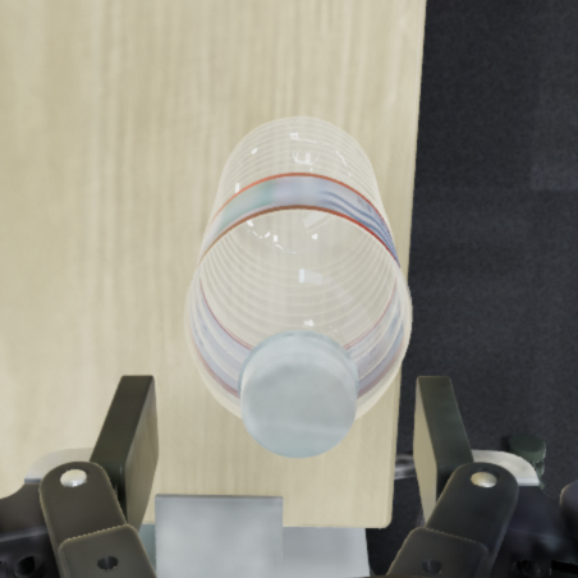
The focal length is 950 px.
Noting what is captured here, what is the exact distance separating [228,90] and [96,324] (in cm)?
11.9

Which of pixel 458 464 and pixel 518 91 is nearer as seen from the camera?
pixel 458 464

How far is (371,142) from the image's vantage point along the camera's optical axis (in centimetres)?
39.0

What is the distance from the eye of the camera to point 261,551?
0.461 m

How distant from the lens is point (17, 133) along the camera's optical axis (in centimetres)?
39.0

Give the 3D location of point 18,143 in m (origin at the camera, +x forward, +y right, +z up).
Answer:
(0.392, -0.111, 0.060)

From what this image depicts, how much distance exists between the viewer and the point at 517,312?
1.315 meters

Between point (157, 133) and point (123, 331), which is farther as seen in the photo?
point (123, 331)

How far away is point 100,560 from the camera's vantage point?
0.144 meters

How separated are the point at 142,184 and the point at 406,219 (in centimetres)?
11.2

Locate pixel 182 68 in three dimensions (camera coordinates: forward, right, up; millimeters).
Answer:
(380, -43, 89)

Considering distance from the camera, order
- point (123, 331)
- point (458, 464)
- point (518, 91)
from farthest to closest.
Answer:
point (518, 91), point (123, 331), point (458, 464)

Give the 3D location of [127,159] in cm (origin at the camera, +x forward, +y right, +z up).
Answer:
(39.4, -6.7, 5.4)

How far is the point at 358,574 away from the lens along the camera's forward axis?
50.7 cm

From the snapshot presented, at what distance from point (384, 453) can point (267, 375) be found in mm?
238

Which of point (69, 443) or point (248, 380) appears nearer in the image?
point (248, 380)

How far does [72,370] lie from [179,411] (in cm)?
5.1

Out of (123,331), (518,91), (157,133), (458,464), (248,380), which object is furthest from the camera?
(518,91)

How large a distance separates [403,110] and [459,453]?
0.229 meters

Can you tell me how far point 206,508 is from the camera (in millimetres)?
452

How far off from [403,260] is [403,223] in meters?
0.017

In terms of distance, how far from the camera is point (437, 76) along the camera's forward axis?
3.917 ft

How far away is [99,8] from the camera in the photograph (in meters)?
0.371
